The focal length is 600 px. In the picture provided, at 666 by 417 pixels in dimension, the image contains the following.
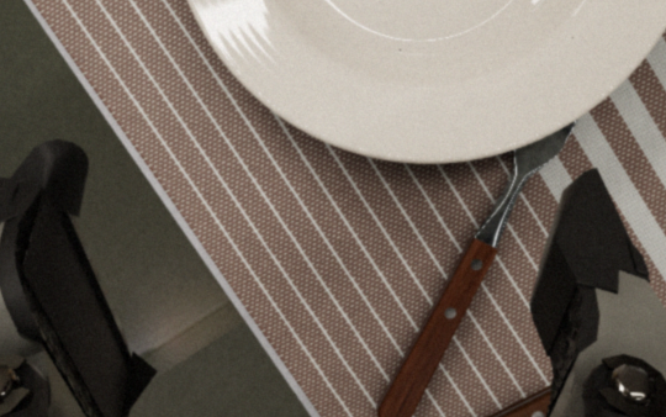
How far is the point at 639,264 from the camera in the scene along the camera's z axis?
0.104 m

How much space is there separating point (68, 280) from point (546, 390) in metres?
0.263

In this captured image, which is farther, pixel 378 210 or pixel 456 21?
pixel 378 210

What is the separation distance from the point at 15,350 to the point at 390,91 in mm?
198

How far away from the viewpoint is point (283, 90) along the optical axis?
246 millimetres

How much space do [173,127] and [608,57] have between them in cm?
19.1

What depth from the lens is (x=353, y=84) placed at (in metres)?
0.252

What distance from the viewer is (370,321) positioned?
29.9 centimetres

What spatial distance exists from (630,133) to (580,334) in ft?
0.739

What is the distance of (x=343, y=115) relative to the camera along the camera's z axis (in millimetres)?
249

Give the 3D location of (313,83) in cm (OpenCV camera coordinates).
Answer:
(-0.8, -5.2, 24.9)

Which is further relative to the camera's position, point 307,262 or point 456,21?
point 307,262

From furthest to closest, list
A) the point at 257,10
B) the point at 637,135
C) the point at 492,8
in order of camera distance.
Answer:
the point at 637,135, the point at 492,8, the point at 257,10

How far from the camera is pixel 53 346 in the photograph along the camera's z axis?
90mm

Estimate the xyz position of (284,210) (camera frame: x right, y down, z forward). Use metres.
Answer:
(-0.024, 0.001, 0.289)

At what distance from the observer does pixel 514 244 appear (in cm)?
29.6

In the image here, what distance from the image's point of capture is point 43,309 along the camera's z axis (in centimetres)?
8.7
